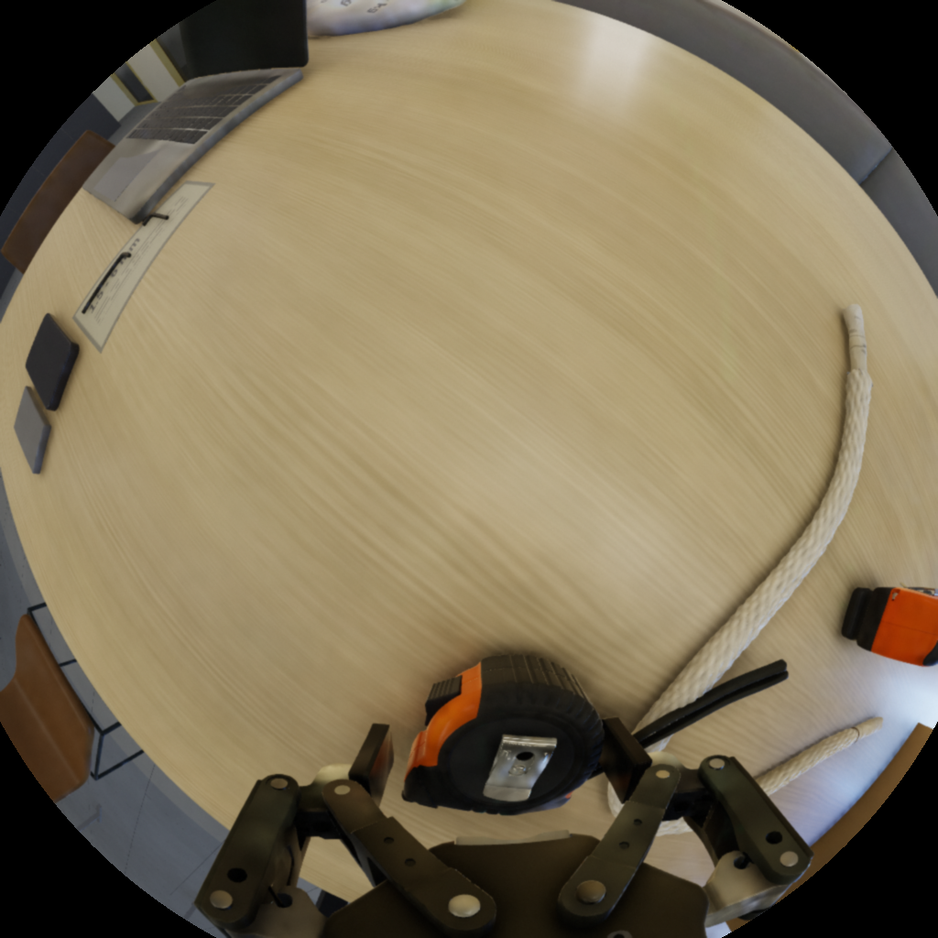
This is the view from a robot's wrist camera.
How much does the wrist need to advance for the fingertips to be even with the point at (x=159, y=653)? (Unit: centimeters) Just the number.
0.5
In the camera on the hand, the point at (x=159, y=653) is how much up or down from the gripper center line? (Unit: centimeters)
up 0.6
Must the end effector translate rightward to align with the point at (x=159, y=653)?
nope
